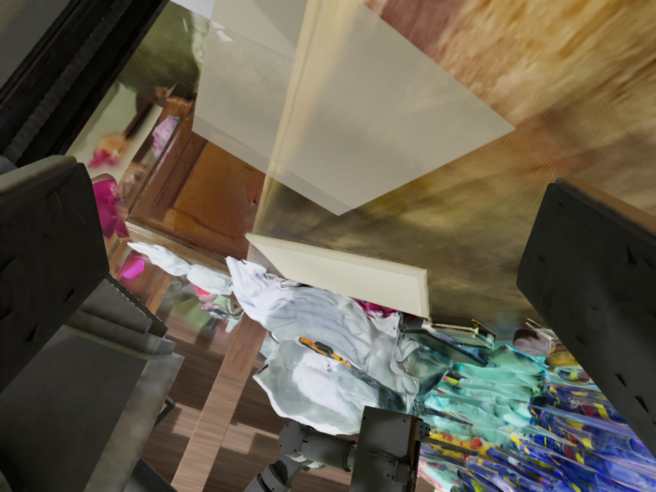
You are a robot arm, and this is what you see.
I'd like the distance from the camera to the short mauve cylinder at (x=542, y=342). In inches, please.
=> 24.2 inches.
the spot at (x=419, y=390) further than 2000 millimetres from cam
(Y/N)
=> N.
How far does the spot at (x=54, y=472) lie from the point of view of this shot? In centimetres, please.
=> 27.1 centimetres.
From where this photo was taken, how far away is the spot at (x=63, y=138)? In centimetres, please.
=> 52.0 centimetres.
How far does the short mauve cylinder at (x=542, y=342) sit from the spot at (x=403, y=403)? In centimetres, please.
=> 36.9 centimetres.
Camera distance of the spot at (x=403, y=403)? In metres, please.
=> 0.877 metres.
